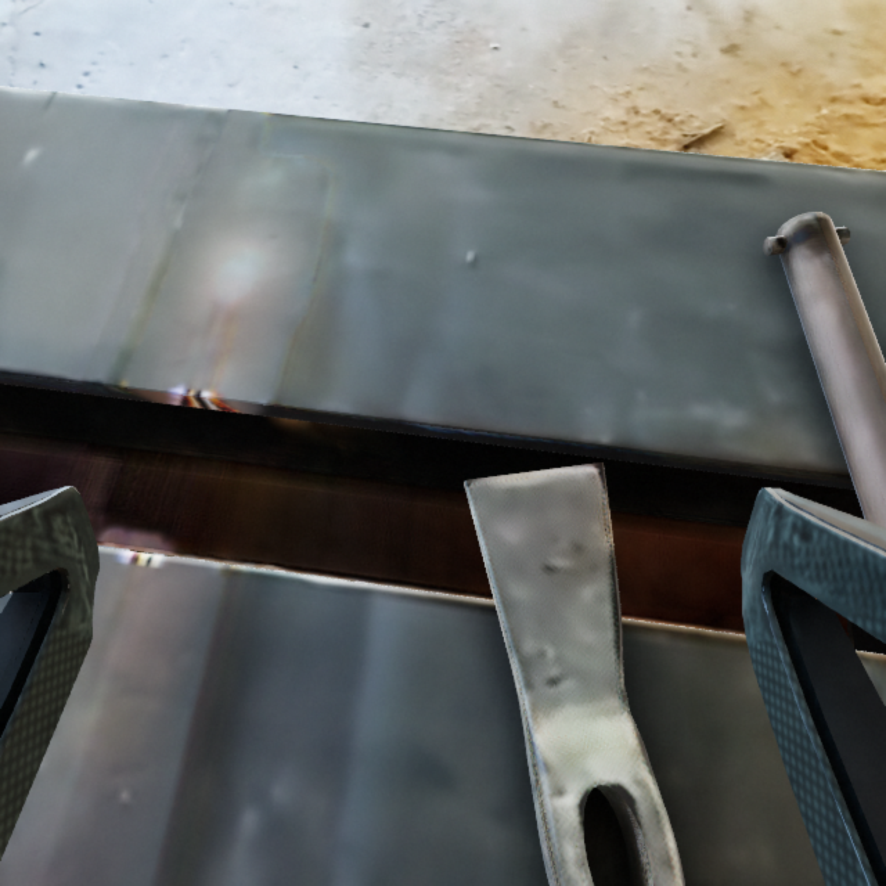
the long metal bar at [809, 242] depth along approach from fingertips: 0.163 m
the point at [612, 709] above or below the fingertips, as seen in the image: below
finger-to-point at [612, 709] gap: 0.111 m
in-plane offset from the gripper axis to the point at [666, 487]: right 0.139 m; down 0.170 m
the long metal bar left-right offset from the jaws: right 0.133 m
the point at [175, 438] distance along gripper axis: 0.313 m
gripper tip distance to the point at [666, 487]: 0.344 m
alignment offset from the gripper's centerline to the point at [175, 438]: left 0.173 m; down 0.163 m
